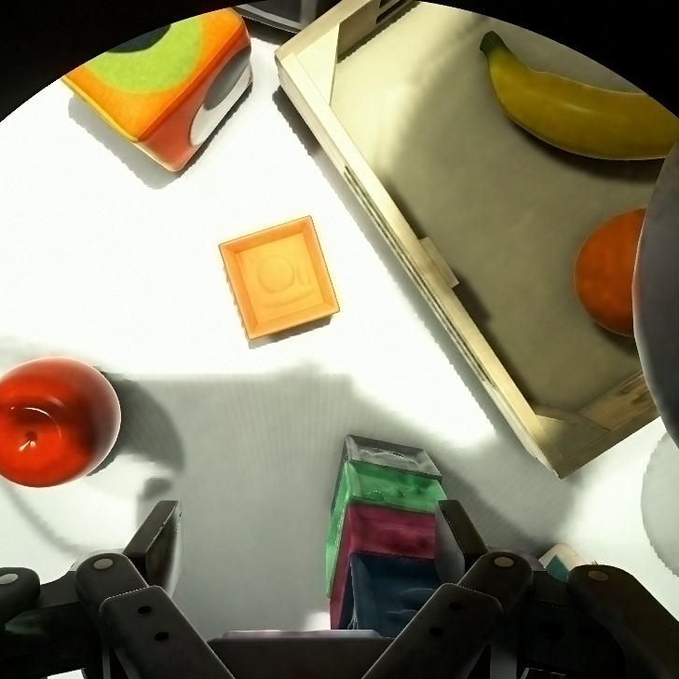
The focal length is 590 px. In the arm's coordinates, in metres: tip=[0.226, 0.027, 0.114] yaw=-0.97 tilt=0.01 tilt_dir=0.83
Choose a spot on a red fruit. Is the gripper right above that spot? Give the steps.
Red fruit: at (48, 415)
Where the gripper would land: (316, 392)
Offset right in the image ≈ -0.141 m
Offset up in the image ≈ 0.001 m
Image right, in the arm's axes = (cos(yaw), sin(yaw)) = (cos(-0.97), sin(-0.97)) = (0.565, -0.825)
Image up, in the arm's axes = (-sin(yaw), cos(yaw)) = (0.825, 0.565)
Move = offset right · image right + offset up · image up = -0.141 · (0.565, -0.825) + 0.001 · (0.825, 0.565) = (-0.079, 0.117) m
New position = tip + move = (0.226, 0.027) + (-0.079, 0.117) = (0.147, 0.144) m
Distance to move = √((-0.079)² + 0.117²) = 0.141 m
Lined up (within 0.02 m)? 0.141 ≥ 0.02, so no
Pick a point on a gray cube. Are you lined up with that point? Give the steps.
Gray cube: at (371, 452)
Where the gripper would land: (316, 392)
Offset right in the image ≈ 0.035 m
Offset up in the image ≈ -0.035 m
Image right, in the arm's axes = (cos(yaw), sin(yaw)) = (cos(-0.97), sin(-0.97)) = (0.565, -0.825)
Image up, in the arm's axes = (-sin(yaw), cos(yaw)) = (0.825, 0.565)
Move = offset right · image right + offset up · image up = 0.035 · (0.565, -0.825) + (-0.035) · (0.825, 0.565) = (-0.009, -0.049) m
New position = tip + move = (0.226, 0.027) + (-0.009, -0.049) = (0.217, -0.022) m
Distance to move = √((-0.009)² + (-0.049)²) = 0.050 m
Lined up (within 0.02 m)? 0.050 ≥ 0.02, so no
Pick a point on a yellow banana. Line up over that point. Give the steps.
Yellow banana: at (555, 99)
Where the gripper would land: (316, 392)
Offset right in the image ≈ 0.131 m
Offset up in the image ≈ 0.170 m
Image right, in the arm's axes = (cos(yaw), sin(yaw)) = (cos(-0.97), sin(-0.97)) = (0.565, -0.825)
Image up, in the arm's axes = (-sin(yaw), cos(yaw)) = (0.825, 0.565)
Move = offset right · image right + offset up · image up = 0.131 · (0.565, -0.825) + 0.170 · (0.825, 0.565) = (0.214, -0.012) m
New position = tip + move = (0.226, 0.027) + (0.214, -0.012) = (0.440, 0.015) m
Distance to move = √(0.214² + (-0.012)²) = 0.214 m
Lined up to begin with (within 0.02 m)? 0.214 ≥ 0.02, so no
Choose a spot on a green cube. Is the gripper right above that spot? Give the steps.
Green cube: at (427, 490)
Where the gripper would land: (316, 392)
Offset right in the image ≈ 0.062 m
Offset up in the image ≈ -0.042 m
Image right, in the arm's axes = (cos(yaw), sin(yaw)) = (cos(-0.97), sin(-0.97)) = (0.565, -0.825)
Image up, in the arm's axes = (-sin(yaw), cos(yaw)) = (0.825, 0.565)
Move = offset right · image right + offset up · image up = 0.062 · (0.565, -0.825) + (-0.042) · (0.825, 0.565) = (0.000, -0.075) m
New position = tip + move = (0.226, 0.027) + (0.000, -0.075) = (0.226, -0.048) m
Distance to move = √(0.000² + (-0.075)²) = 0.075 m
Lined up (within 0.02 m)? 0.075 ≥ 0.02, so no
